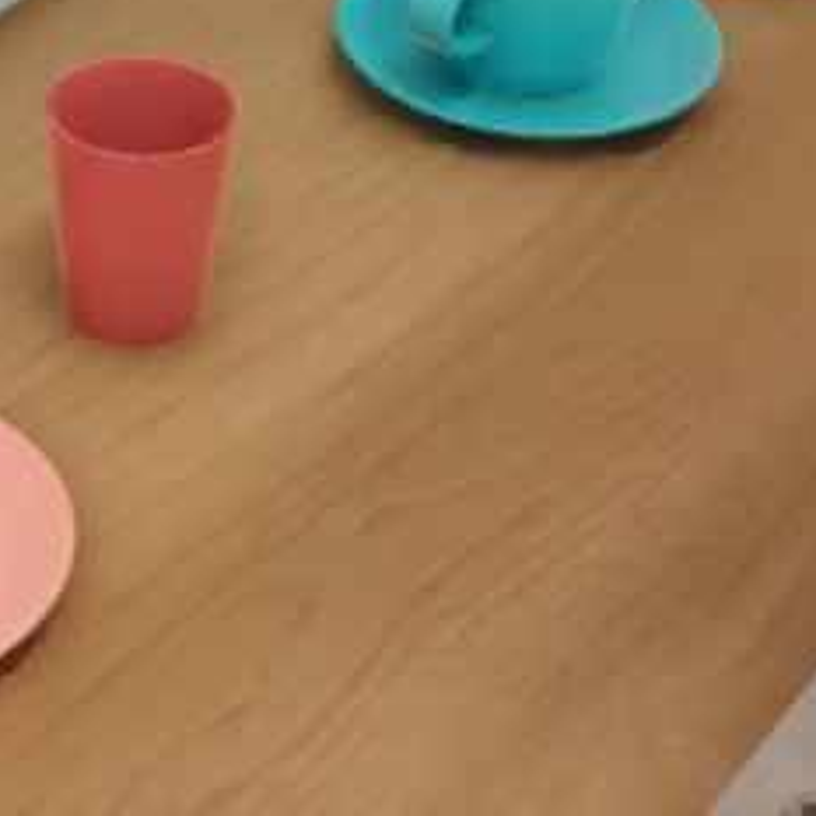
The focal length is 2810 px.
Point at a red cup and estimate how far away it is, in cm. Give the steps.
Position in the image: (134, 138)
Edges: (141, 56), (141, 345)
Size in pixels = 345 - 56 = 289 px
True size: about 6.4 cm
Depth = focal length * true size / size in pixels = 2810 * 6.4 / 289 = 62.2 cm
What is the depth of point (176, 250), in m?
0.604
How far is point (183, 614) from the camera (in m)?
0.551
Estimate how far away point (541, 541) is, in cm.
57.4
